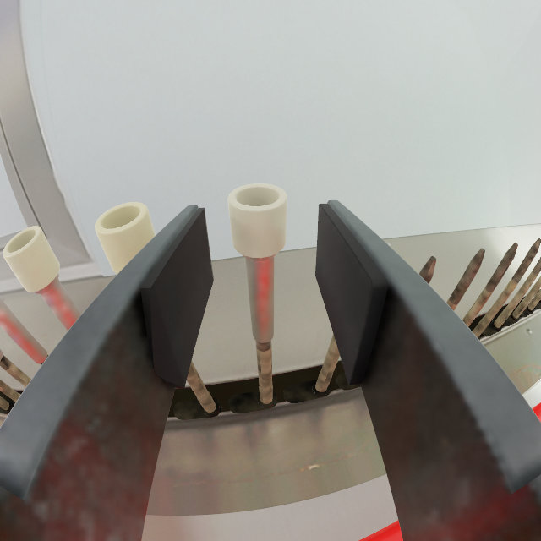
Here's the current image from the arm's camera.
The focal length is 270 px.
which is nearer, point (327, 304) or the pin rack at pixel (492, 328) Point (327, 304)
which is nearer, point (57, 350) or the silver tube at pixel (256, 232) Point (57, 350)
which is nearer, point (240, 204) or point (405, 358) Point (405, 358)
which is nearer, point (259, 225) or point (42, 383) Point (42, 383)
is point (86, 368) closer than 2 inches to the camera Yes
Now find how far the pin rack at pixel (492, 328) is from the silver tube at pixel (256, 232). 13.8 inches
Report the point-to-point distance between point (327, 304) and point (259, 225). 1.4 inches
